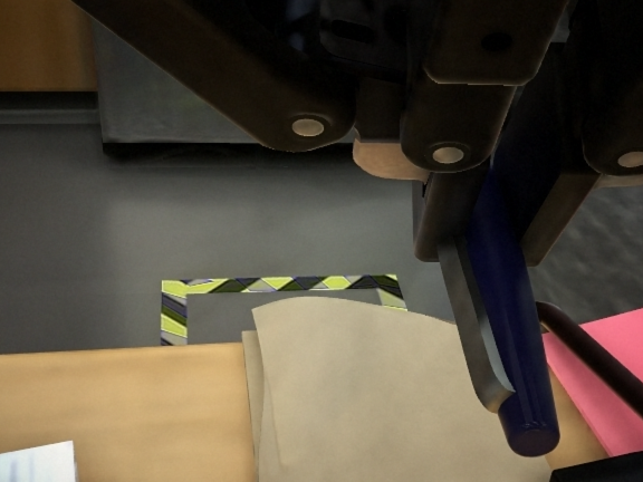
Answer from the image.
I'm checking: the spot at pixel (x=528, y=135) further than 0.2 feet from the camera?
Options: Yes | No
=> Yes
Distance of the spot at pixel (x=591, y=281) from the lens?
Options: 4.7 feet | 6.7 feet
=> 6.7 feet
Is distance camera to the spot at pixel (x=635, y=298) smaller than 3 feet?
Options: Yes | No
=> No
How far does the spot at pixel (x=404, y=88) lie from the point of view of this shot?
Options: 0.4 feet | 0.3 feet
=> 0.4 feet
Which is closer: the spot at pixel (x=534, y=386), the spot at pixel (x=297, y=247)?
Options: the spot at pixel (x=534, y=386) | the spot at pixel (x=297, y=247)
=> the spot at pixel (x=534, y=386)
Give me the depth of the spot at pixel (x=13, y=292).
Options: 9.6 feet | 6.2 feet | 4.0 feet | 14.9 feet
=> 6.2 feet
